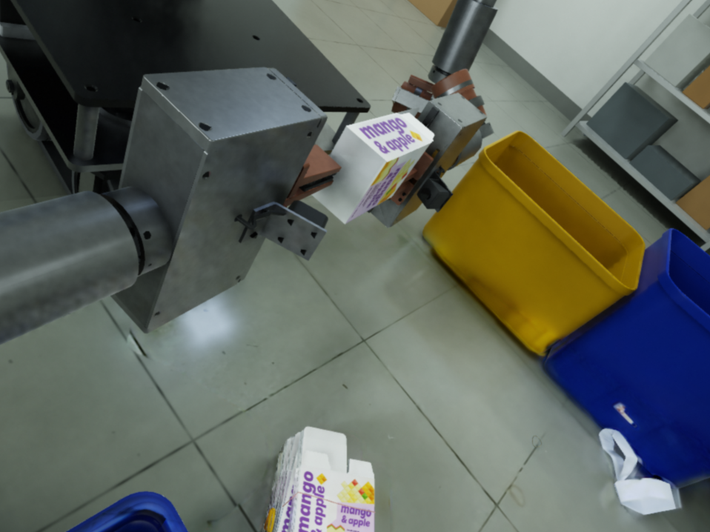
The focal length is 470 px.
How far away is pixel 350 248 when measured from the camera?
3.806 feet

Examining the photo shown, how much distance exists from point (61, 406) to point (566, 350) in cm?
107.1

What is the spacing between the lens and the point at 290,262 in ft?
3.370

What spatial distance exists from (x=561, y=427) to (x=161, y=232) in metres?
1.126

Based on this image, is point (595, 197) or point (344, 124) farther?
point (595, 197)

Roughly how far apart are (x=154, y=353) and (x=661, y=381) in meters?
1.059

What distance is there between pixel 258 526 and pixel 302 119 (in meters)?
0.618

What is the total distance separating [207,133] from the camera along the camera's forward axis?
18.9 cm

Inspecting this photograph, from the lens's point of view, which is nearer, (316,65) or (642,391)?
(316,65)

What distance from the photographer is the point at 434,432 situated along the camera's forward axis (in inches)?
35.87

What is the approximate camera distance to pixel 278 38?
80.7 cm

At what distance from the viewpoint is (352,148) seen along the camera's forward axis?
34.8cm

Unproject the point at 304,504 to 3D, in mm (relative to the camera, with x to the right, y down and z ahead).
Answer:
(-64, 300, 584)

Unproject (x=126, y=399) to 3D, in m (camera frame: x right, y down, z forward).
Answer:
(-0.334, 0.194, 0.681)

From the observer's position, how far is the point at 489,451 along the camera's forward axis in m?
0.946

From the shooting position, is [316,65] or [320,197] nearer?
[320,197]

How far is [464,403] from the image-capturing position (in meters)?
1.000
